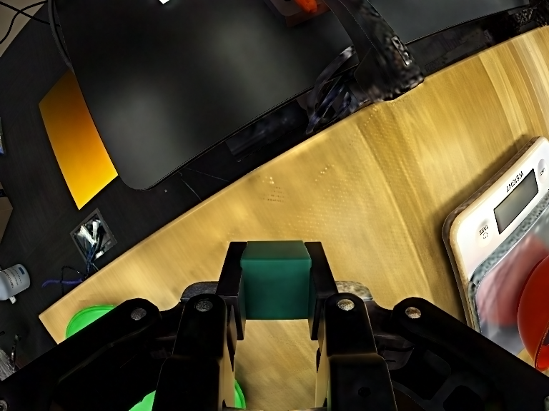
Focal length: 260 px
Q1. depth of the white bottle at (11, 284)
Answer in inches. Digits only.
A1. 31.2

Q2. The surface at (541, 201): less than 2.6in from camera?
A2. no

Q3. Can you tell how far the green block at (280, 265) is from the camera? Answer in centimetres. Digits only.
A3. 8.9

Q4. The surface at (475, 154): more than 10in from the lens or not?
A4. no

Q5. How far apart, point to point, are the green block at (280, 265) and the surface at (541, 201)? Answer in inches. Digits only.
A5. 9.0

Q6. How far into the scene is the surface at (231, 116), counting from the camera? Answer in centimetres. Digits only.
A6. 14.5

